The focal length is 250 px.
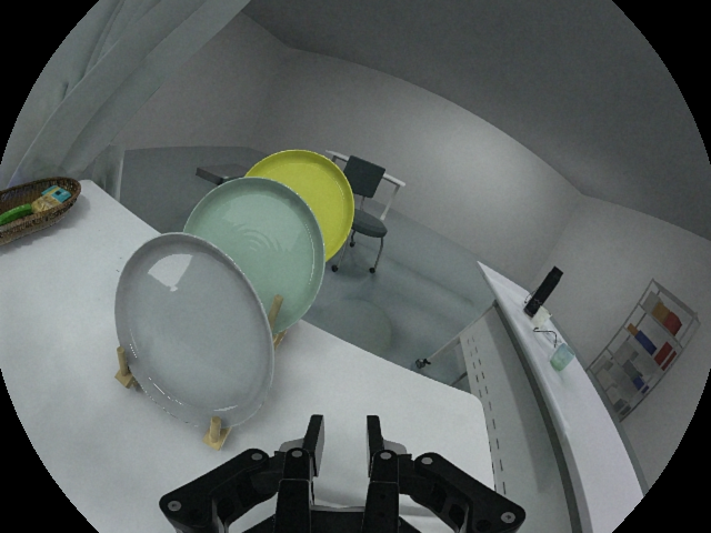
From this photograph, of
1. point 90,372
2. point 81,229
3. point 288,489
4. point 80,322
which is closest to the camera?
point 288,489

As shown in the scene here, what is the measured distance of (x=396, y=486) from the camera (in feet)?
0.228

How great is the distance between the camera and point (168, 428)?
0.177 m

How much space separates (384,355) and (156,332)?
1.449 m

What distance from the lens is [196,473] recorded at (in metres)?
0.154

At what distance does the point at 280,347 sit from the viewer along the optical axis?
353 mm

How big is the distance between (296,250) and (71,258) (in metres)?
0.436

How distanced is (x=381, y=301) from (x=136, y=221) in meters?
1.816

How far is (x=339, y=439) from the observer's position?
0.262 meters

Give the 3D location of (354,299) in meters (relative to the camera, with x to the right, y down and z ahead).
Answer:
(-0.004, 0.248, 1.914)

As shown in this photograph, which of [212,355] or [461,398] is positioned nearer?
[212,355]

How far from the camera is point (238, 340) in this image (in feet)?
0.627

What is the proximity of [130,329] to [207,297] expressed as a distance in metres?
0.114

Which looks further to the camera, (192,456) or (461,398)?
(461,398)

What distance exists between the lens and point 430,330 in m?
1.966

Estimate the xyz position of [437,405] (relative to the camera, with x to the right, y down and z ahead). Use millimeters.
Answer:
(136, 233, 367)

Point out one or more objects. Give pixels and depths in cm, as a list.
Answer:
- grey plate (208, 342): 19.0 cm
- frosted tumbler (566, 354): 56.4 cm
- chair (376, 227): 201.2 cm
- wooden plate rack (212, 434): 16.8 cm
- black cylinder (531, 304): 89.9 cm
- brown wicker basket (78, 187): 31.2 cm

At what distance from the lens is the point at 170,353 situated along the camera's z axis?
0.190 meters
